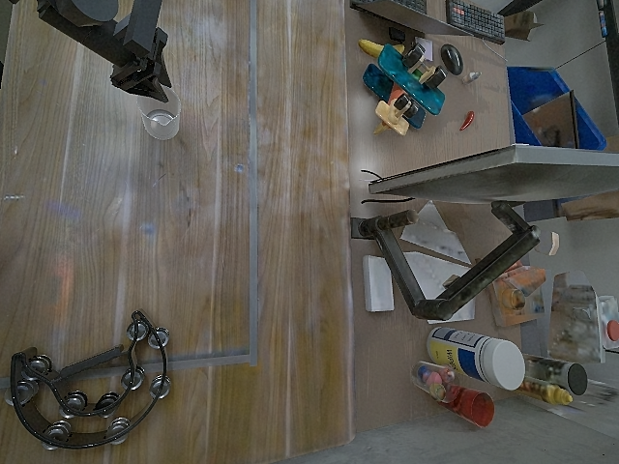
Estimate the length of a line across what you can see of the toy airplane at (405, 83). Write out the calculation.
Real size ≈ 21.9 cm
Endpoints: (404, 56), (407, 131)
Apparent size = √((407 - 404)² + (131 - 56)²) = 75 px
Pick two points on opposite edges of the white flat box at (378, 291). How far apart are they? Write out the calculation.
Real size ≈ 14.4 cm
Endpoints: (376, 257), (380, 311)
Apparent size = √((380 - 376)² + (311 - 257)²) = 54 px
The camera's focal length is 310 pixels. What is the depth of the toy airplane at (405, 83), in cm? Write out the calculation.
Depth = focal length · real size / apparent size = 310 · 21.9 / 75 = 90.5 cm
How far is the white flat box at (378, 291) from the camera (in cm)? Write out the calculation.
Depth = focal length · real size / apparent size = 310 · 14.4 / 54 = 82.7 cm
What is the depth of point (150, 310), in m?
0.616
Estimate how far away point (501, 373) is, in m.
0.731
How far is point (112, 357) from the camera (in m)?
0.545
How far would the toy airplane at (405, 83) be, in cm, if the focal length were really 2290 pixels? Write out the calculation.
Depth = focal length · real size / apparent size = 2290 · 21.9 / 75 = 668.7 cm
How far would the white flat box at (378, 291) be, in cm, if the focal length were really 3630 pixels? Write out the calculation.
Depth = focal length · real size / apparent size = 3630 · 14.4 / 54 = 968.0 cm
